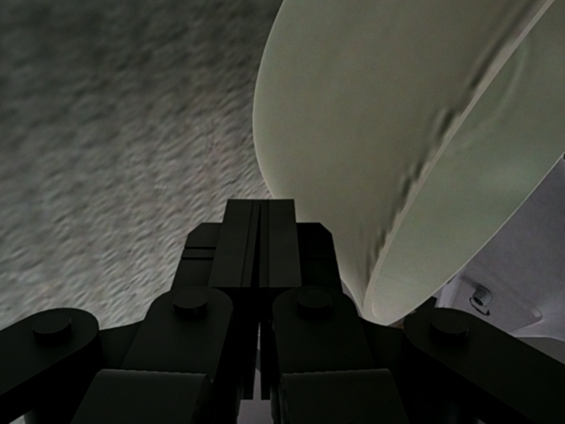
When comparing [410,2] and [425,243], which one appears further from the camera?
[425,243]

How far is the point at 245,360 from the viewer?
0.107m

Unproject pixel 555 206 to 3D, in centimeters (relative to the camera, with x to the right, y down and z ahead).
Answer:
(21.9, -0.4, 52.7)

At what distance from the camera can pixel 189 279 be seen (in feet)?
0.364

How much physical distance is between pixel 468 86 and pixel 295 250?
0.038 m

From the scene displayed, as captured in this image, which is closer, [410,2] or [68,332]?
[68,332]

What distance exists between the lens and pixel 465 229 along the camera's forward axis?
0.199 metres

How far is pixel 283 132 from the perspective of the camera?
0.130 meters

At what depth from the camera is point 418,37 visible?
0.351 ft

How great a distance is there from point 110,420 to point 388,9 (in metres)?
0.078

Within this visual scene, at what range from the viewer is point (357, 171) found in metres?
0.118

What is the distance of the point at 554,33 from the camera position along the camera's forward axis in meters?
0.192

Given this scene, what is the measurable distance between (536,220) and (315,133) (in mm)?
450

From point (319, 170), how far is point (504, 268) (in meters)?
0.449

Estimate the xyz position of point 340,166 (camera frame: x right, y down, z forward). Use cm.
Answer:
(1.1, -0.8, 12.1)

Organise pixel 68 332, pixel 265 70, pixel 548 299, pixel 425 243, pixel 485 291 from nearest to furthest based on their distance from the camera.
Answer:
1. pixel 68 332
2. pixel 265 70
3. pixel 425 243
4. pixel 548 299
5. pixel 485 291

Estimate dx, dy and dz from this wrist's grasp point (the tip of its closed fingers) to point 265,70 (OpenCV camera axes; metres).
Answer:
(0.001, -0.037, 0.000)

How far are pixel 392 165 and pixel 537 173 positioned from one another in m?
0.110

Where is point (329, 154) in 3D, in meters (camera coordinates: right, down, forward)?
(0.009, -0.011, 0.122)

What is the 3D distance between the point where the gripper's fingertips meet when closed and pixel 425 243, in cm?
7.7

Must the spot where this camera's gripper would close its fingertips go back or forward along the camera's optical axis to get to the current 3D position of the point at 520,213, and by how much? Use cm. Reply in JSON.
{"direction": "forward", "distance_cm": 39.7}

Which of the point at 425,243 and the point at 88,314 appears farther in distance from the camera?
the point at 425,243

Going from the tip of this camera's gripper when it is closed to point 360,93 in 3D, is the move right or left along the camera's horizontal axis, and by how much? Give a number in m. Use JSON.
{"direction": "right", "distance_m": 0.018}

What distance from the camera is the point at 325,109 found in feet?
0.392

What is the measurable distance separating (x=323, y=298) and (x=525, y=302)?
481 mm

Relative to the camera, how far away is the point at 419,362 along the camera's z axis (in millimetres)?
86

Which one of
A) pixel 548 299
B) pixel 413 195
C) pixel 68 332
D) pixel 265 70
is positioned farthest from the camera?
pixel 548 299
